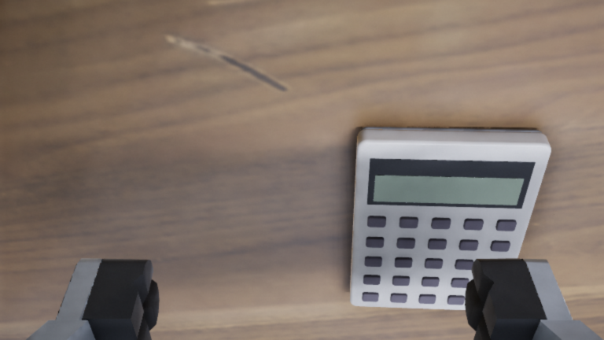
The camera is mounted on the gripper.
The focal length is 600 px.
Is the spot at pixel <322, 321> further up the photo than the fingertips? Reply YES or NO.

NO

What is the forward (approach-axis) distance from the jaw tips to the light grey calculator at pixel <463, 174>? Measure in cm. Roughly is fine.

5 cm

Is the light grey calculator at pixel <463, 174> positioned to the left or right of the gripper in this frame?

right

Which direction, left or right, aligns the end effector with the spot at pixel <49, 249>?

left

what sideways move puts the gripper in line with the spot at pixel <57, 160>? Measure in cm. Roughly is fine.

9 cm left

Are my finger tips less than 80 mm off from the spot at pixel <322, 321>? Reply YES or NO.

NO

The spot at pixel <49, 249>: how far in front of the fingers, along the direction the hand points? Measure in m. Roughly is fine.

0.07 m

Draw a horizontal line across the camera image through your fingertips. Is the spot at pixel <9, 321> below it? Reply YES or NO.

YES

